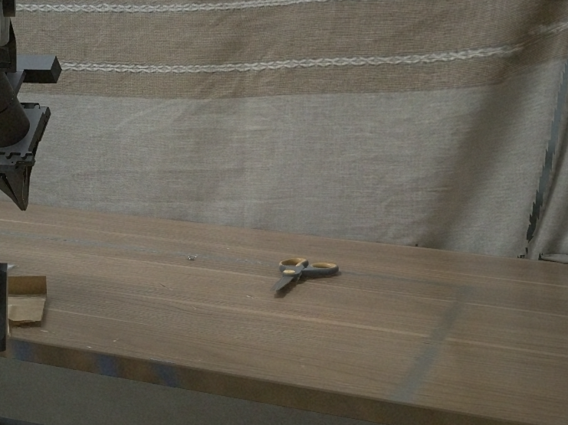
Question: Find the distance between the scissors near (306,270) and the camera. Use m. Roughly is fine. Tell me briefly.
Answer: The scissors near (306,270) sits 1.3 m from the camera.

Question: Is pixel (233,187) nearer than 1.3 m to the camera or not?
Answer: No

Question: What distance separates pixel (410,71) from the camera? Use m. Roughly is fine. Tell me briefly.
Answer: Pixel (410,71) has a depth from the camera of 1.5 m.

